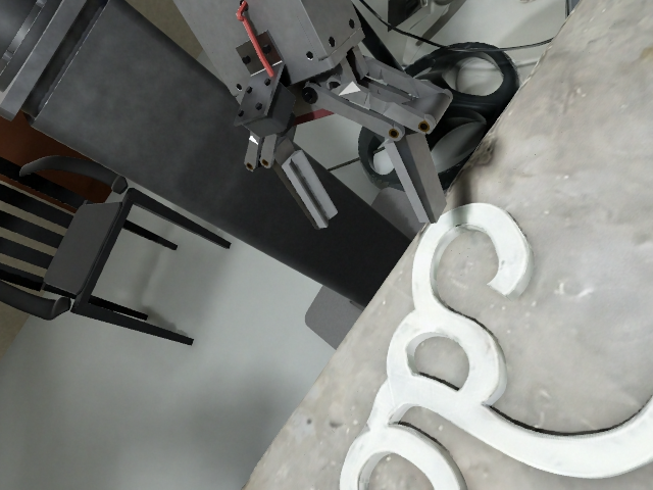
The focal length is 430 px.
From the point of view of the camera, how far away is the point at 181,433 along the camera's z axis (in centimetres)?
132.1

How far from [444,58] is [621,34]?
93.0 cm

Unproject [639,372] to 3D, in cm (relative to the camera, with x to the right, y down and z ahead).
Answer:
(18.0, 7.3, 25.6)

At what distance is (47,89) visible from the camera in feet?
1.339

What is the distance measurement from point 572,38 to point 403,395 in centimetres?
33.3

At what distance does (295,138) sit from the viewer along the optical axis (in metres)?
1.601

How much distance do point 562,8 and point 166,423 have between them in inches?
64.56

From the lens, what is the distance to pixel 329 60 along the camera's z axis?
22.0 centimetres

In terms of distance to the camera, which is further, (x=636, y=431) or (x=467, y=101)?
(x=467, y=101)

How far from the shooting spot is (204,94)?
1.620 feet

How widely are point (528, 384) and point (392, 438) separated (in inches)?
4.01

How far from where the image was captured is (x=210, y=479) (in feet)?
3.821

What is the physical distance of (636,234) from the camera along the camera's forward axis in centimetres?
28.6

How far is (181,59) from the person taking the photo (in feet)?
1.529

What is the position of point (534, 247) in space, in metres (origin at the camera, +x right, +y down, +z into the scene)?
(0.153, 0.002, 0.323)

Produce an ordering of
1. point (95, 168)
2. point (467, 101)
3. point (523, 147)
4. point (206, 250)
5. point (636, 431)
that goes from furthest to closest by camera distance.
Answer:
point (206, 250) → point (95, 168) → point (467, 101) → point (523, 147) → point (636, 431)

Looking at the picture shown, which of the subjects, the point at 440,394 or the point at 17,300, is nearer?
the point at 440,394
